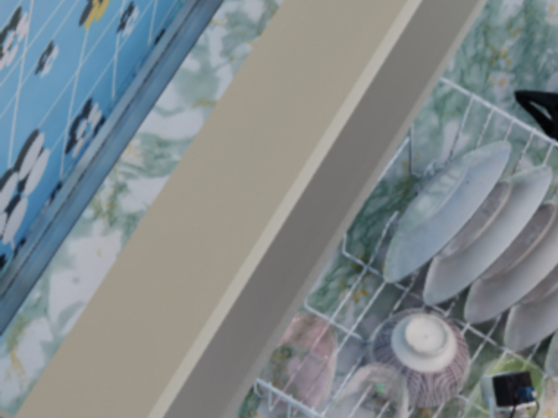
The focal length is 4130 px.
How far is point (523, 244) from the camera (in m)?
4.396
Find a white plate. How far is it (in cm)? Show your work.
Location: (455, 191)
Edge pixels: (383, 278), (501, 140)
Apparent size = √((501 − 383)² + (278 − 140)²) = 182 px
Physical size ≈ 19.4 cm
Depth = focal length × physical size / apparent size = 4130 × 19.4 / 182 = 440.2 cm
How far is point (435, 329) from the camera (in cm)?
436.7
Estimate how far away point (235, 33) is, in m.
4.595
